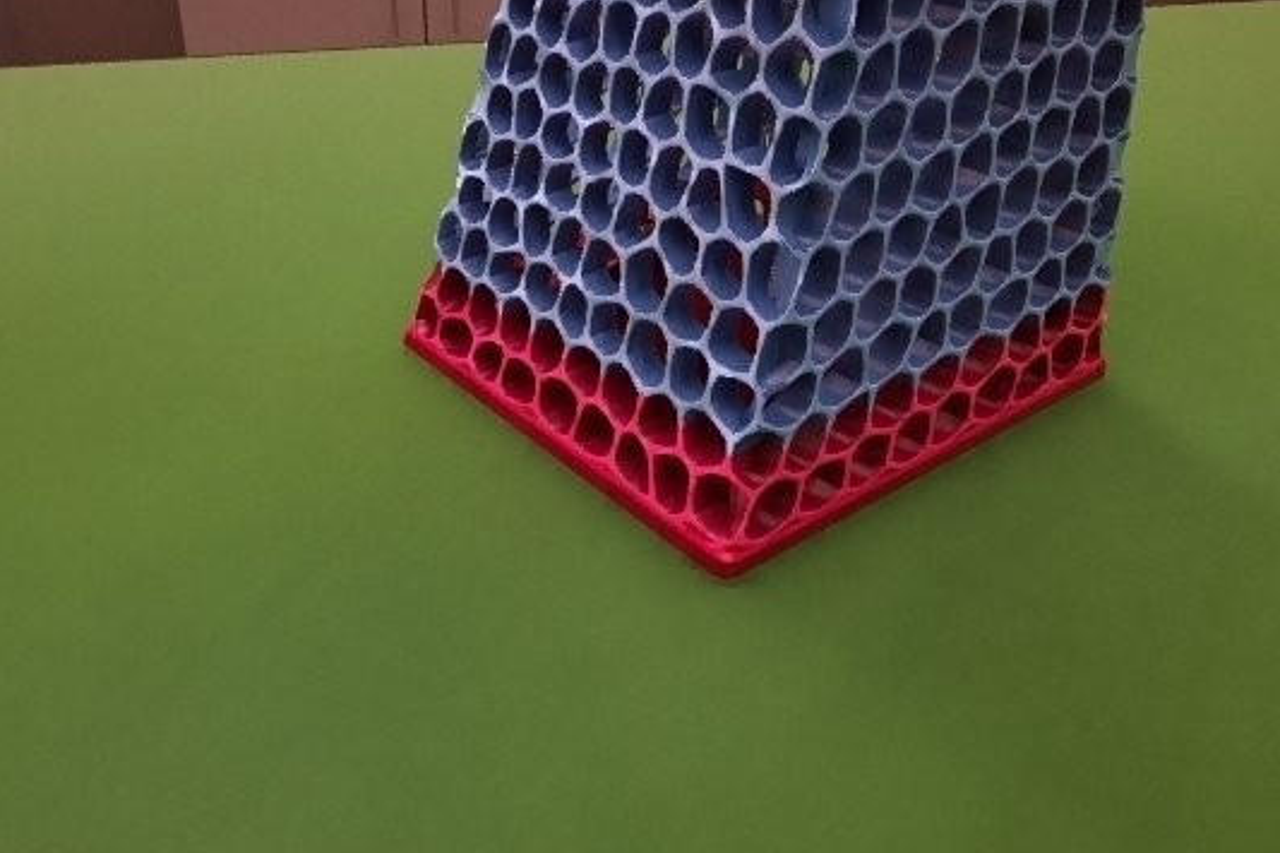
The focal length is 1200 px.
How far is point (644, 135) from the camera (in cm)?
25.6
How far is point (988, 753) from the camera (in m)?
0.201
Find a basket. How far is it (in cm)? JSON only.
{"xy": [872, 241], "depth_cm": 23.5}
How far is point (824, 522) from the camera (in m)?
0.253
